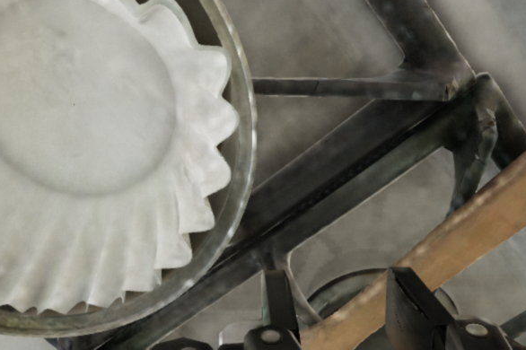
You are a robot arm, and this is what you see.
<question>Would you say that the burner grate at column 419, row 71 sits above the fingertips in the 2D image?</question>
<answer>yes</answer>
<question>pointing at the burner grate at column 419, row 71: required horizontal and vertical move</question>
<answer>0.049 m right, 0.066 m up</answer>
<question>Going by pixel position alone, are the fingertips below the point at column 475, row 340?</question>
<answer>no</answer>
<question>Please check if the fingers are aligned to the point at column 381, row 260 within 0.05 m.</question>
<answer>no</answer>
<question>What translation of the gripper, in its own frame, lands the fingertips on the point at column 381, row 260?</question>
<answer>0.056 m right, 0.046 m down, 0.148 m forward</answer>
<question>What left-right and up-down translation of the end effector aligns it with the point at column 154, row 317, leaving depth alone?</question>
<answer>0.075 m left, 0.067 m down</answer>
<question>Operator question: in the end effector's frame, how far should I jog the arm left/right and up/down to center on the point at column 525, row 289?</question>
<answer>0.143 m right, 0.065 m down</answer>
